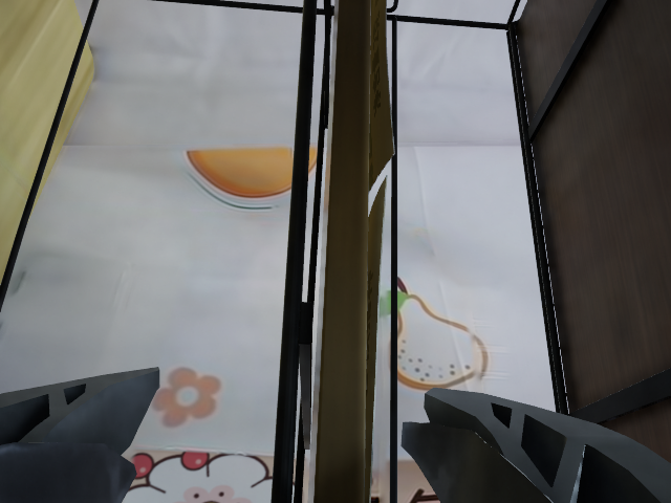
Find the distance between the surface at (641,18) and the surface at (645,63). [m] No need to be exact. 0.02 m
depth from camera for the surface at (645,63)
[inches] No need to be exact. 10 in.
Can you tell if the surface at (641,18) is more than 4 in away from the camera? Yes.
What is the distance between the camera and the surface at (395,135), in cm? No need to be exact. Looks like 37 cm.
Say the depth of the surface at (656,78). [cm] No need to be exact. It's roughly 24 cm from the lens.
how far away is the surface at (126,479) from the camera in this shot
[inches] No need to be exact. I'd estimate 4 in.
